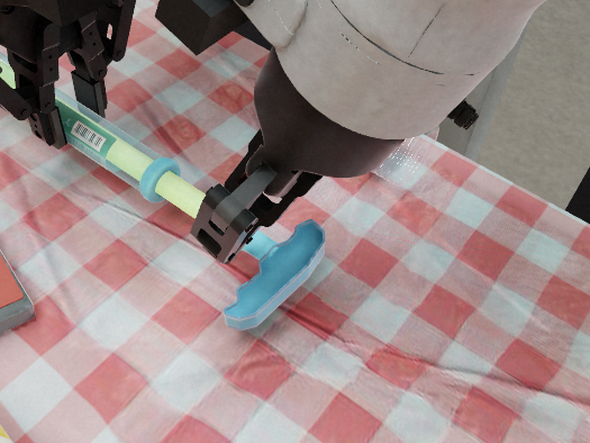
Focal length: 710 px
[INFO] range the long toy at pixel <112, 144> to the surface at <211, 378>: 0.17 metres.
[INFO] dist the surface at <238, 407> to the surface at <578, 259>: 0.27 metres.
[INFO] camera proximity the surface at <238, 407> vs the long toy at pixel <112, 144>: The surface at <238, 407>.
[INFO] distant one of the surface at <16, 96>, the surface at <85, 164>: The surface at <85, 164>.
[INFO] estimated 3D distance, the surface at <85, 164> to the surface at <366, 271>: 0.23 metres.
